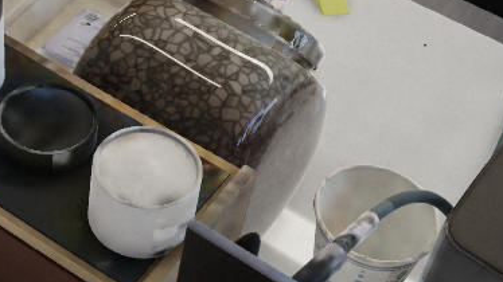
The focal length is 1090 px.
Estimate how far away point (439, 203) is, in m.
0.717
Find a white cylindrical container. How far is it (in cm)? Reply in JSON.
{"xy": [152, 222], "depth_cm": 61.8}
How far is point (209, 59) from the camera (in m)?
0.772
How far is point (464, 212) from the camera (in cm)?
66.1
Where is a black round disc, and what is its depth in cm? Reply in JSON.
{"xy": [34, 114], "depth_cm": 69.7}
